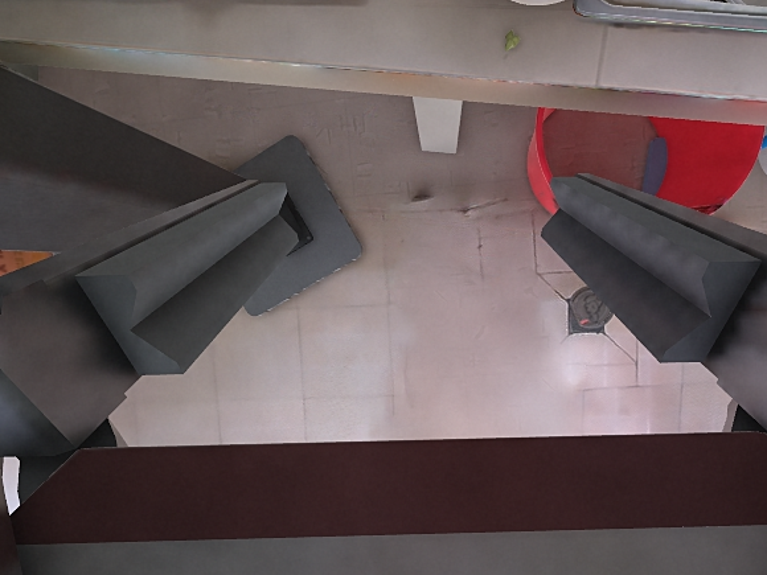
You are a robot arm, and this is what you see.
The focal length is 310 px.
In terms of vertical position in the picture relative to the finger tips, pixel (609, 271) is further down.
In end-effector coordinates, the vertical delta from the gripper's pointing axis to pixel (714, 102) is 3.1 cm up.
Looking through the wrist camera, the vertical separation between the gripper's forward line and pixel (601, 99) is 3.4 cm up.
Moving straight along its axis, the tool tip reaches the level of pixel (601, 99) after 23.6 cm.
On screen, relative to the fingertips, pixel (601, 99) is higher.
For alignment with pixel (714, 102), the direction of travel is right.
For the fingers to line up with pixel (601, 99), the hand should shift 17.7 cm right.
